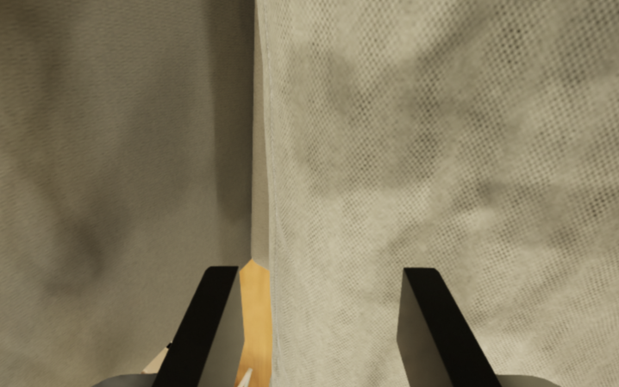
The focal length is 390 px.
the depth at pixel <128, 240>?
Pixel <128, 240> sits about 0.410m away.
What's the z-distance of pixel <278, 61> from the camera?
Somewhere near 0.130m.
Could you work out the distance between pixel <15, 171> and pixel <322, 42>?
About 0.287m, straight-line.
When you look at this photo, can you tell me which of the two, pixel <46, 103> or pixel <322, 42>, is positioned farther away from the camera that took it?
I think pixel <46, 103>.
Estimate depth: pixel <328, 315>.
About 0.171m from the camera.
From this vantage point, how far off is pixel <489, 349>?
0.163m or so.
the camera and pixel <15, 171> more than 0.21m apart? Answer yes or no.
yes
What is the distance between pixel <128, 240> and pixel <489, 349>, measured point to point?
Straight line: 0.364m.
